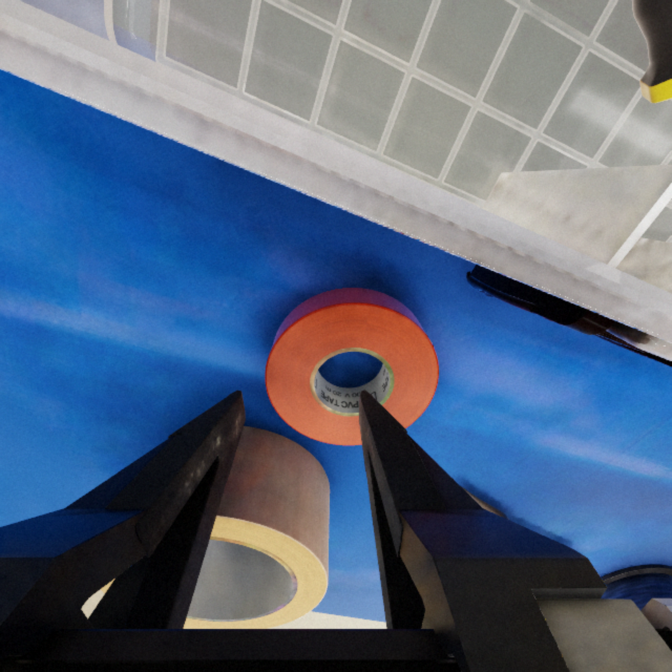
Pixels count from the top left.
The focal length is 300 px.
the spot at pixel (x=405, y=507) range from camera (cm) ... 6.5
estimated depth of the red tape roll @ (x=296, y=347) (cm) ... 11.9
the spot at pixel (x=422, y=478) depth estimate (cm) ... 7.4
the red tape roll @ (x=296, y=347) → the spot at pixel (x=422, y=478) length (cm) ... 6.6
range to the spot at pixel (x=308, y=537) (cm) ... 13.4
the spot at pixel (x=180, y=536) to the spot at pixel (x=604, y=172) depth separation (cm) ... 2.1
